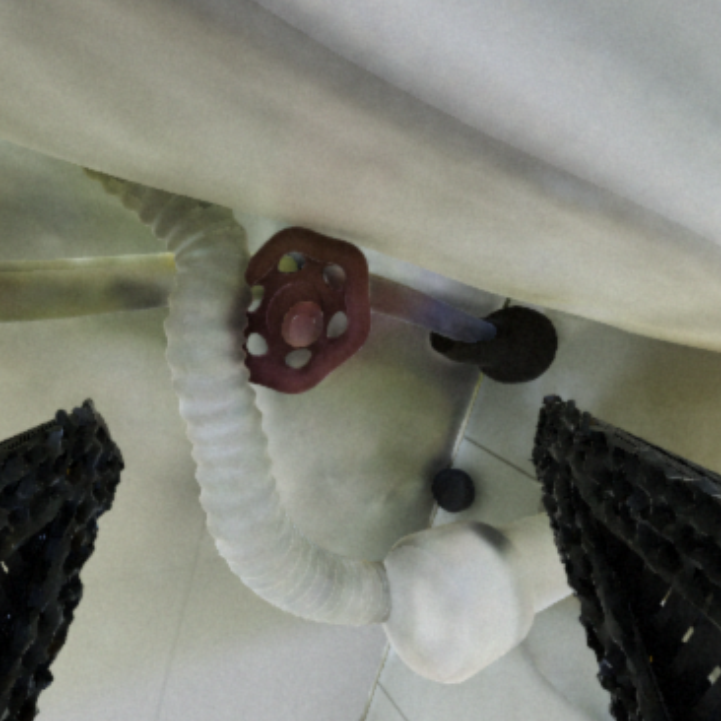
Input: Could you estimate how much farther the point at (217,337) is from the camera than the point at (607,601), in centimeters?
Output: Approximately 8.5 centimetres
Input: is the point at (40,682) behind the white floor pipe at (499,589) depth-wise
Reply YES or NO.
Output: NO
Input: Based on this photo, what's the distance between the white floor pipe at (499,589) and the point at (361,507), in centimeters?
Output: Approximately 22.2 centimetres
Input: The point at (560,361) and the point at (412,562): which of them is farther from the lens?
Output: The point at (560,361)
Input: distance the point at (40,682) and the point at (217,337)
I need it in centimeters.
Output: Approximately 10.4 centimetres
Input: Which of the point at (633,511) and the point at (361,507) is the camera farther from?
Output: The point at (361,507)
Input: How far is the point at (607,601) to the point at (633,511), in centimeters?
Output: Approximately 1.6 centimetres
Input: What is the true 3D distance from the point at (560,361) to the point at (412,562), in centimeters?
Output: Approximately 25.7 centimetres
